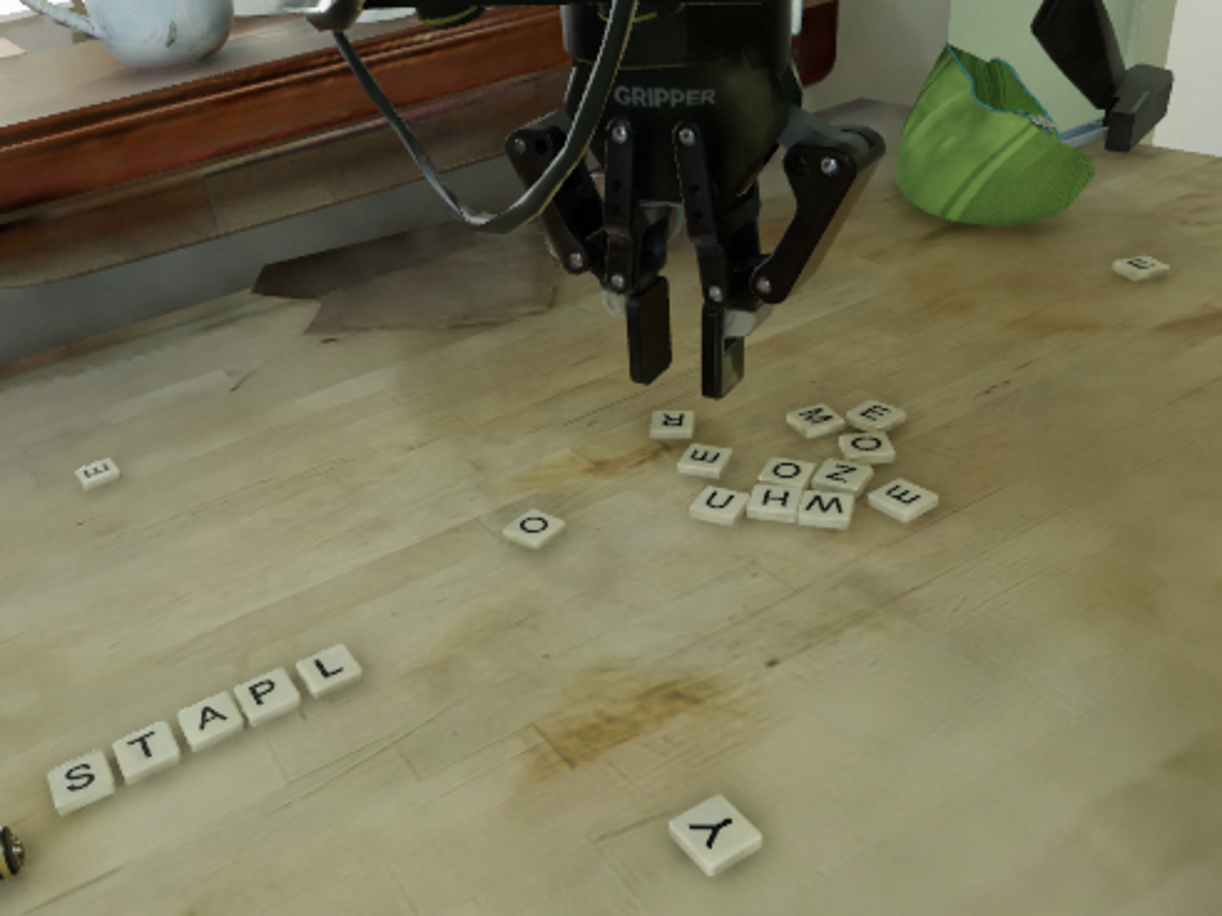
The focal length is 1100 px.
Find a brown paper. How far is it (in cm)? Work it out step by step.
Position in the image: (436, 260)
Opposite edges: (254, 285), (554, 266)
Span in the image = √((554 − 254)² + (285 − 266)²) = 301 px
Real span ≈ 20.4 cm
Depth = focal length × real span / span in the image = 1100 × 20.4 / 301 = 74.6 cm
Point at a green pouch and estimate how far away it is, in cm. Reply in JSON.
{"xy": [1011, 143], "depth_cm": 62.2}
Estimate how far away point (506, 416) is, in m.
0.534
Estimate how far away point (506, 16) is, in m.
0.633
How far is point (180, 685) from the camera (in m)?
0.395
